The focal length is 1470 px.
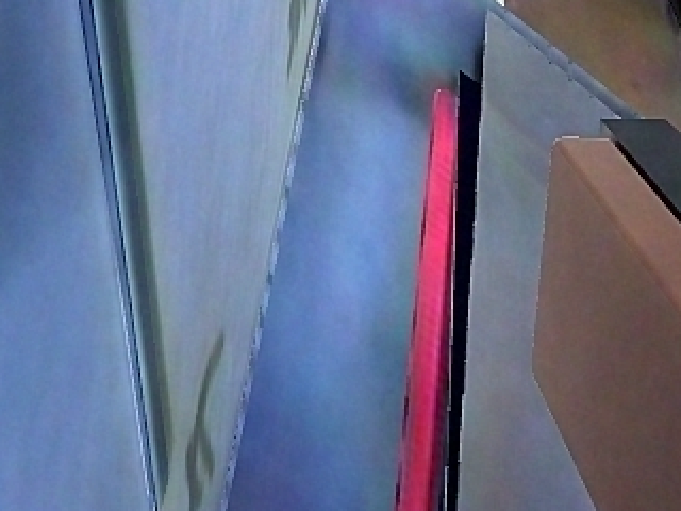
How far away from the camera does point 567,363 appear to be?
0.267 ft

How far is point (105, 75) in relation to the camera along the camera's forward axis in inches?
4.02

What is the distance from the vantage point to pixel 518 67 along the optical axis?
28.4 centimetres

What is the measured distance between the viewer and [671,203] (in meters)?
0.07

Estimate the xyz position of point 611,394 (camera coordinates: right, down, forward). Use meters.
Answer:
(0.013, 0.007, 0.073)

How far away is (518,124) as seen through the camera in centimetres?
27.2

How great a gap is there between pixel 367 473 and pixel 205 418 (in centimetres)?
4.6

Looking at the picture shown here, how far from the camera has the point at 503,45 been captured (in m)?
0.28

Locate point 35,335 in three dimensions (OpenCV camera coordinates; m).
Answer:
(-0.019, 0.005, 0.091)

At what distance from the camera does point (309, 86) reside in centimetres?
23.9

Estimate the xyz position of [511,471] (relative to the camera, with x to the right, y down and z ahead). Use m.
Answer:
(0.025, 0.031, 0.220)

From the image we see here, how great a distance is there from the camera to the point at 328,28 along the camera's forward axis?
25.1 cm

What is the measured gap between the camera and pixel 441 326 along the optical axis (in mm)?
229

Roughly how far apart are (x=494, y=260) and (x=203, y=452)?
93mm
